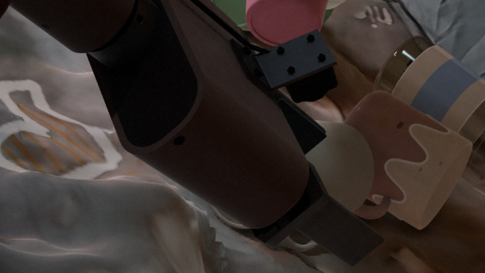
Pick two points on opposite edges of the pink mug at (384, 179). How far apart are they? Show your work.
Real size ≈ 9.7 cm
Opposite edges: (363, 217), (422, 113)
Size in the image = √((422 − 363)² + (217 − 113)²) = 120 px
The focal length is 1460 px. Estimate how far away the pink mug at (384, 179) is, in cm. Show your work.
Distance from the camera = focal length × real size ÷ size in the image = 1460 × 9.7 ÷ 120 = 118.0 cm
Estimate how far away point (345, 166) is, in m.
1.079
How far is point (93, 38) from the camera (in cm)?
63.5
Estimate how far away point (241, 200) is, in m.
0.658
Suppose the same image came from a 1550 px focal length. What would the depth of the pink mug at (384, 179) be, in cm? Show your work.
Distance from the camera = focal length × real size ÷ size in the image = 1550 × 9.7 ÷ 120 = 125.3 cm
